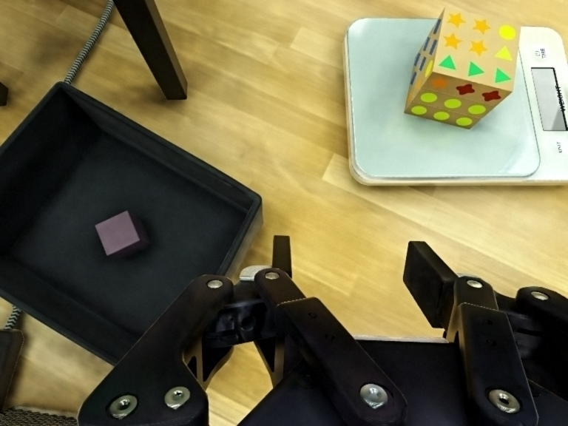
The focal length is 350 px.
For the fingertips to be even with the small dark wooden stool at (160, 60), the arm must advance 135 millimeters.
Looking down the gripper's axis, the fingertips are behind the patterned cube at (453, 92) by 114 millimeters.
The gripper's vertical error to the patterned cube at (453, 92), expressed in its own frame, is 73 millimeters up.
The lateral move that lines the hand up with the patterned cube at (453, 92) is 92 millimeters right.
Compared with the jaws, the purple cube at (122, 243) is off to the left.
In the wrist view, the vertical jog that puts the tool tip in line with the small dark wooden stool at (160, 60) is 95 millimeters up.
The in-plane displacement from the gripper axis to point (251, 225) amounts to 51 millimeters left and 12 millimeters down.
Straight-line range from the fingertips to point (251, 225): 84 millimeters.
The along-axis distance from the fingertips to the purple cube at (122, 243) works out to 78 millimeters.
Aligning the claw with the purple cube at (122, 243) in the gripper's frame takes 146 millimeters left and 30 millimeters down.
